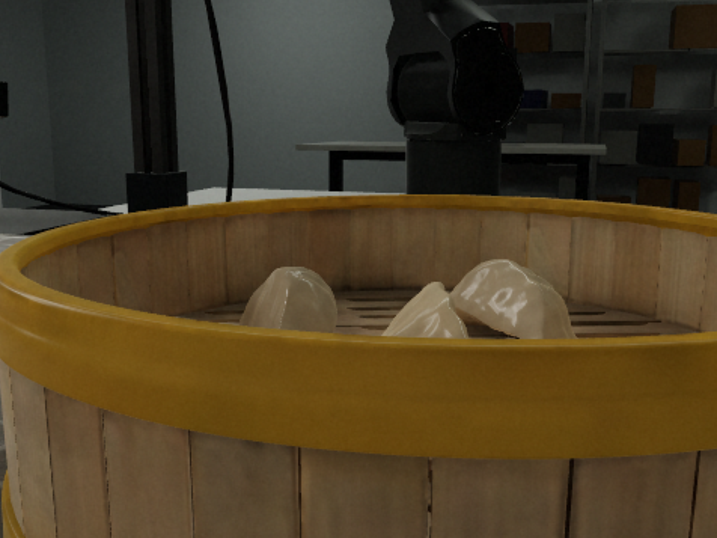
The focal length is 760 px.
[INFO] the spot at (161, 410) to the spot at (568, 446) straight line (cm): 5.8
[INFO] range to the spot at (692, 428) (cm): 10.3
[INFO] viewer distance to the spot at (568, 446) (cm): 10.1
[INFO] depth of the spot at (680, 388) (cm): 10.2
